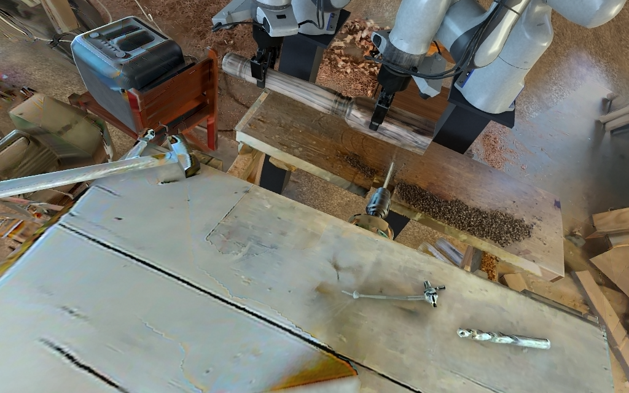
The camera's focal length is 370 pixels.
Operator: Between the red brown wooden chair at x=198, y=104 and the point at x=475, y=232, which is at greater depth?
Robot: the red brown wooden chair at x=198, y=104
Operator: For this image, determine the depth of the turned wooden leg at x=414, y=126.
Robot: 90.9 centimeters
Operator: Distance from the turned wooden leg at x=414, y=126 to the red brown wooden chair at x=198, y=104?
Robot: 106.1 centimeters
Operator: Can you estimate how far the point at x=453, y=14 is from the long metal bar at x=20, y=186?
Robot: 88.0 centimeters
